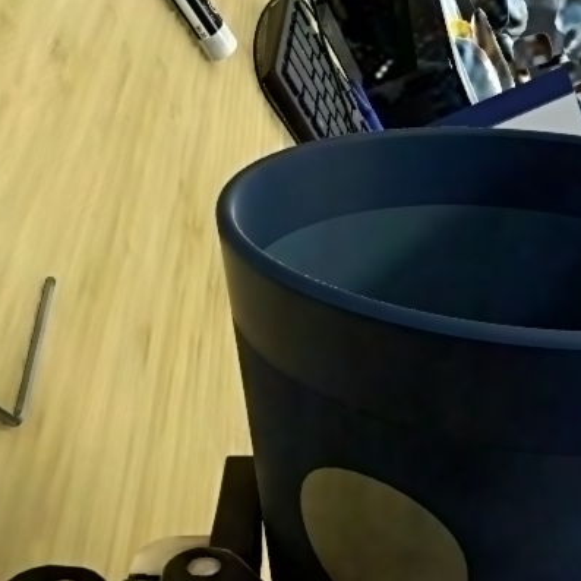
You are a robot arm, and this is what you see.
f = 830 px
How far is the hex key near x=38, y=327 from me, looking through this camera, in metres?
0.247

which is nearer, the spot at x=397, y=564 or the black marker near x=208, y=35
spot at x=397, y=564

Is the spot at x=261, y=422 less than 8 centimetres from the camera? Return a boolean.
False

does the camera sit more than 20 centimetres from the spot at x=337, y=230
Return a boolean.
False

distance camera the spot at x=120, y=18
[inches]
15.1

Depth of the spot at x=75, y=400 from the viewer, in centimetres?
25.6

